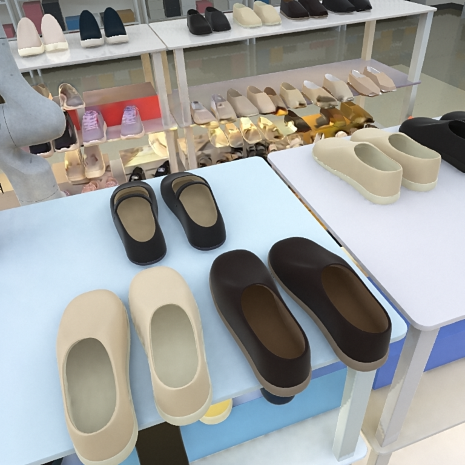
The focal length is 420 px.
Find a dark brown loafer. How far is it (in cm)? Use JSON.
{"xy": [345, 321], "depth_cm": 45.6}
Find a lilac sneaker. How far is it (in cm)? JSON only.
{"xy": [132, 127], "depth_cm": 173.3}
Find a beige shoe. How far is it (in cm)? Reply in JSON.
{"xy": [91, 168], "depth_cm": 192.3}
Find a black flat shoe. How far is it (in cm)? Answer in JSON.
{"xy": [201, 229], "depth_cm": 62.9}
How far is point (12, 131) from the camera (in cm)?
100.9
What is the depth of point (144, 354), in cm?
50.7
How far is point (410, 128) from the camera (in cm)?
88.7
